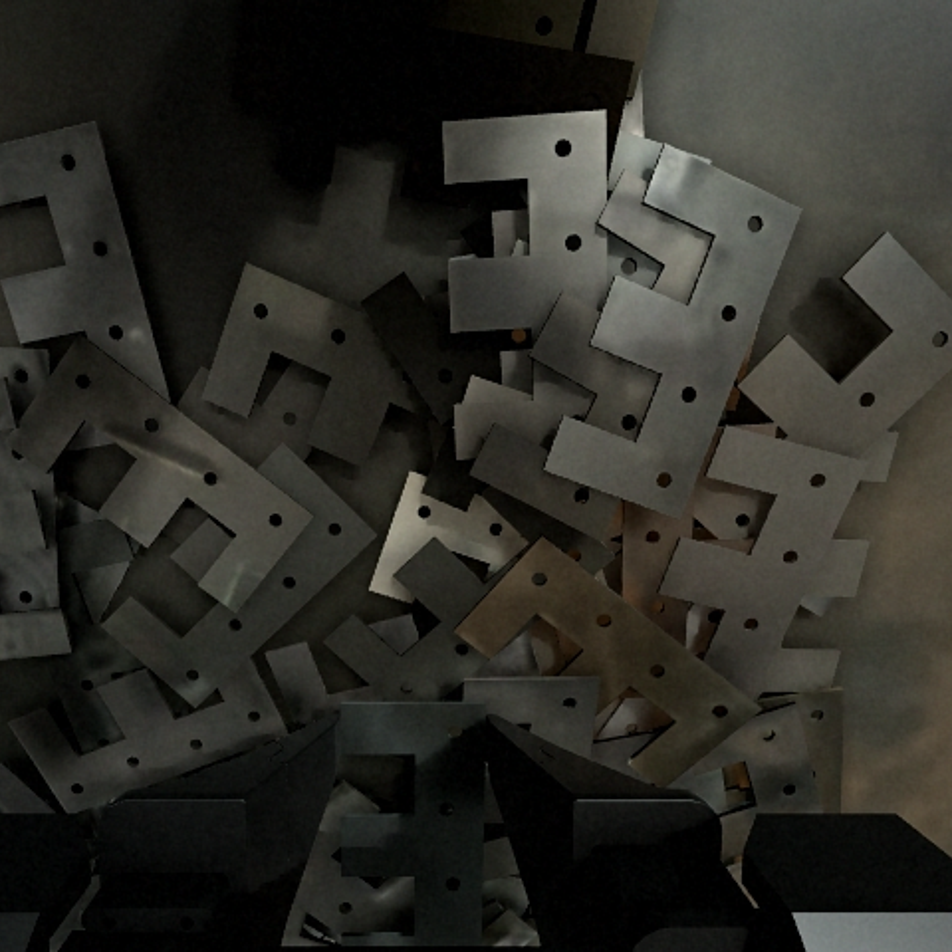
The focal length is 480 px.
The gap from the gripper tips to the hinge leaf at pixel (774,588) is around 13.4 centimeters.
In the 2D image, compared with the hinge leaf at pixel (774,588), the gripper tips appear lower.
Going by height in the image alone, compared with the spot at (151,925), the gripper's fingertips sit higher.
